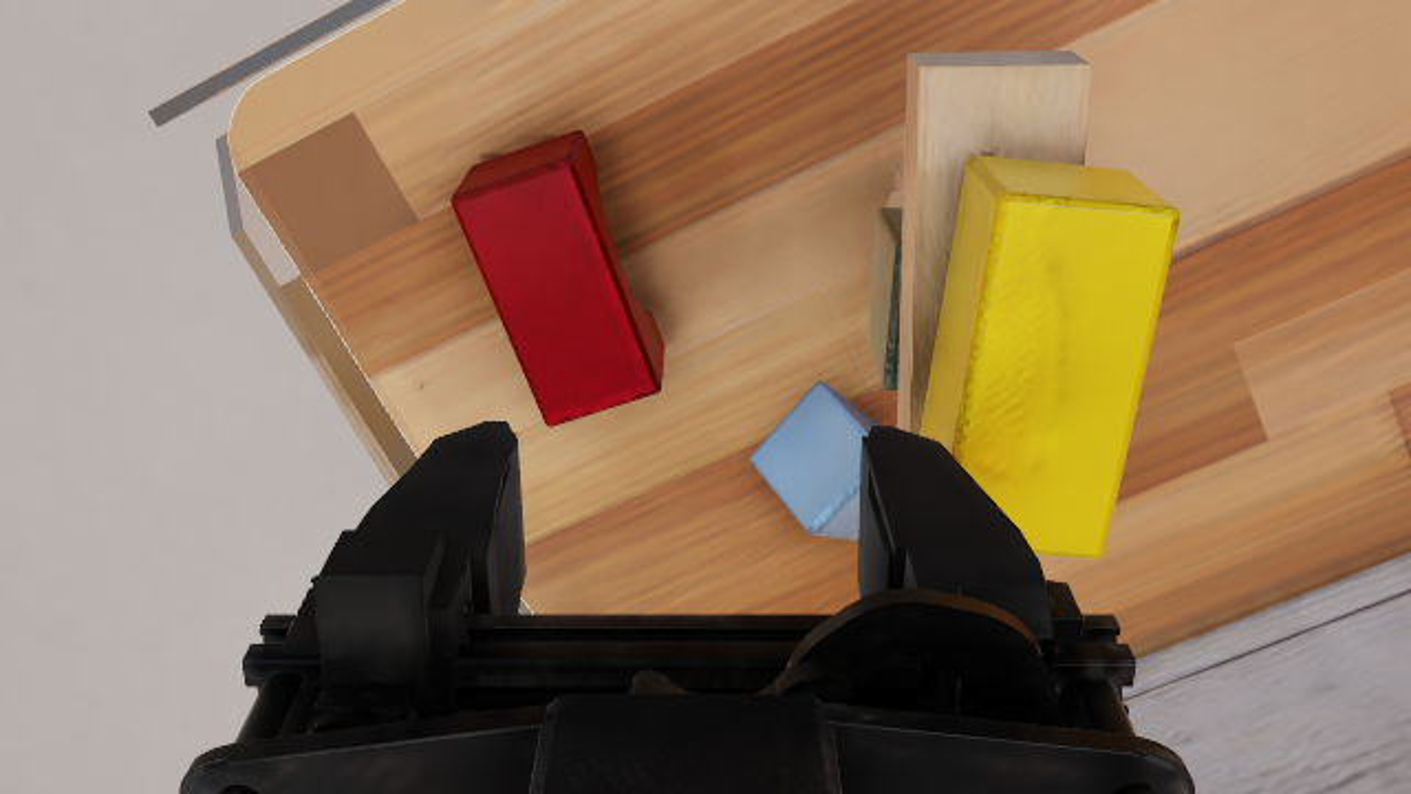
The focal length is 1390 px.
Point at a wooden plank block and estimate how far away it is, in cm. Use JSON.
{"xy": [960, 104], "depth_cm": 23.4}
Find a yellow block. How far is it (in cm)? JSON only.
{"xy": [1076, 265], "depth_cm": 21.4}
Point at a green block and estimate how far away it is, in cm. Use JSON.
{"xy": [891, 283], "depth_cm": 26.2}
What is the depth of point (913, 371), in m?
0.25
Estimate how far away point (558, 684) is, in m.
0.16
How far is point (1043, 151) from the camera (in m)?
0.24
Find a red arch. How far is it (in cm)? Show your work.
Pixel: (567, 256)
Endpoints: (511, 152), (608, 407)
Span in the image = √((608 - 511)² + (407 - 152)²) = 273 px
Real span ≈ 6.4 cm
Distance from the camera = focal length · real span / span in the image = 1390 · 6.4 / 273 = 32.6 cm
